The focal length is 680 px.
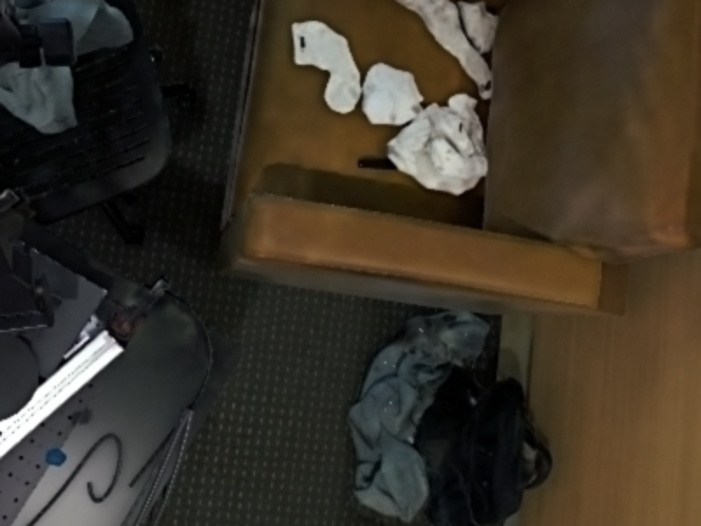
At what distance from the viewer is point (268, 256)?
111.0cm

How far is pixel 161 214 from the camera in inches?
68.10

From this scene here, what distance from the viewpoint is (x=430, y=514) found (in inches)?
73.01

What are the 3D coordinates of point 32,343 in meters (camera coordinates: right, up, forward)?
(-0.430, -0.109, 0.914)

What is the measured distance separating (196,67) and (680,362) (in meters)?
1.329

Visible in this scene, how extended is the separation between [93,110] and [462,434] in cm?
113.1

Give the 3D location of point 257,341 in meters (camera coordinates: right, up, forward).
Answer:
(-0.242, -0.204, 1.769)

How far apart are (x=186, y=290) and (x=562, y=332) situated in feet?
3.037

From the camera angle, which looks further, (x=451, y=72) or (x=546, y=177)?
(x=451, y=72)

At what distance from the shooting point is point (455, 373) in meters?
1.770

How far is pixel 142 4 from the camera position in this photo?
1756 millimetres

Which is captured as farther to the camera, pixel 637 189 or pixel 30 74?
pixel 637 189

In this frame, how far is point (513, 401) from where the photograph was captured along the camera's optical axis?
5.161ft

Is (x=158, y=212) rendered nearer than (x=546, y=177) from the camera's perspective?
No

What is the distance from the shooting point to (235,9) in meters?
1.819

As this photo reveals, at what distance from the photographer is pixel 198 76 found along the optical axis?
1.780 meters

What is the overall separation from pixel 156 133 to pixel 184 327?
1.463 feet
